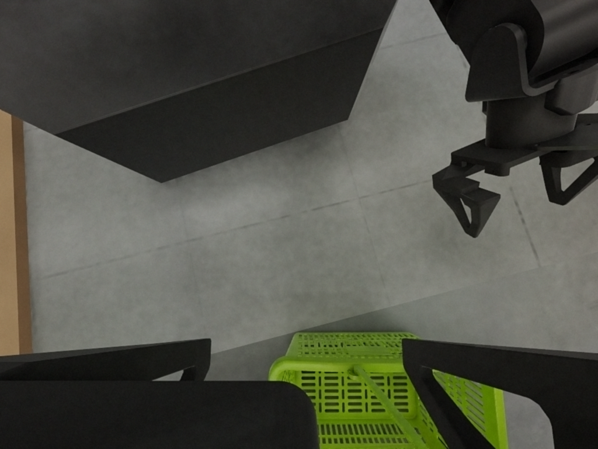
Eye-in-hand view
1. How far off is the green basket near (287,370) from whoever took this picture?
approximately 366 mm
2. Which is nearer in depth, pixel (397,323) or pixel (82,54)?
pixel (82,54)
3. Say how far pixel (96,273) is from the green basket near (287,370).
approximately 519 mm
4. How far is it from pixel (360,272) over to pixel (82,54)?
approximately 617 mm
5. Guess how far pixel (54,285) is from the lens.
approximately 482 mm
